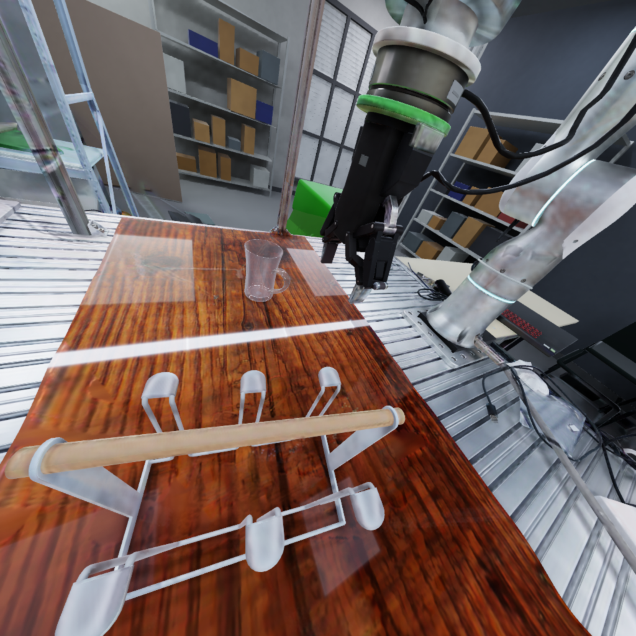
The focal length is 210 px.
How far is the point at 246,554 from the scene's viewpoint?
0.12 metres

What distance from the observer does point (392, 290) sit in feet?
2.56

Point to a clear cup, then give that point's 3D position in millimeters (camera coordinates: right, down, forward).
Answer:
[257, 259], at (-128, -124, 438)

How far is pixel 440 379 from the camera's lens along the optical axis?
1.682 feet

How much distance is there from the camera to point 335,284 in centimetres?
69.5

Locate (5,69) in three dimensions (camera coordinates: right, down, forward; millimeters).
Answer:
(-512, -407, 341)

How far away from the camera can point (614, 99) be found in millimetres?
331

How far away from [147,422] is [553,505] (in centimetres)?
67.7

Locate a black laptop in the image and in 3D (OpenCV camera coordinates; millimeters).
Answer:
(538, 337), at (918, 82, 868)

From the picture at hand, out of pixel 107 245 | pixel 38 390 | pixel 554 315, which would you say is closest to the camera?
pixel 38 390

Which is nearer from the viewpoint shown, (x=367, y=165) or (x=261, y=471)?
(x=367, y=165)

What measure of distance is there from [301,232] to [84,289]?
186.9cm

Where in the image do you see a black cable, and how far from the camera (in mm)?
[590,452], 463 mm

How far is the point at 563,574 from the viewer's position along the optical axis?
0.30 m

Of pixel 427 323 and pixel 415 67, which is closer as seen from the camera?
pixel 415 67

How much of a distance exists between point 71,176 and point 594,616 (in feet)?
7.31

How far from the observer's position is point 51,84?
0.91 m

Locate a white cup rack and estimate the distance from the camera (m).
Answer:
(65,467), 0.111 m

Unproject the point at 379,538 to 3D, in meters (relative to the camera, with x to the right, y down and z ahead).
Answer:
(0.079, 0.284, 0.268)

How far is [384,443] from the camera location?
1.174 feet

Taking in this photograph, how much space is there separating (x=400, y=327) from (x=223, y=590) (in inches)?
23.57
